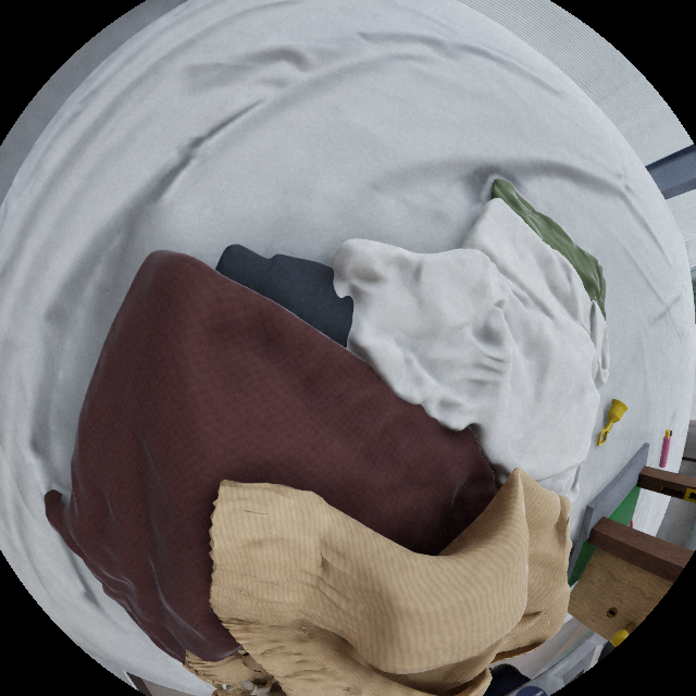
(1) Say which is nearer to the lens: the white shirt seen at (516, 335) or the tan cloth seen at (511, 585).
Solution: the tan cloth
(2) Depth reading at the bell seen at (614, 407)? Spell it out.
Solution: two hundred twenty-three millimetres
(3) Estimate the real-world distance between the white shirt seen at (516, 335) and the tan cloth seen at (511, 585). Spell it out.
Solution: one hundred forty millimetres
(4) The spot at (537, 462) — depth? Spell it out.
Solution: one hundred forty-four millimetres
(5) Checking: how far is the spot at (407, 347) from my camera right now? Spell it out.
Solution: one hundred forty-six millimetres
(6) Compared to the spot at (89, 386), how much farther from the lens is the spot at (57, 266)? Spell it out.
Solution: twenty-one millimetres
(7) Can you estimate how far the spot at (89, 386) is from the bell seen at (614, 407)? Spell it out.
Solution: four hundred seventy-eight millimetres
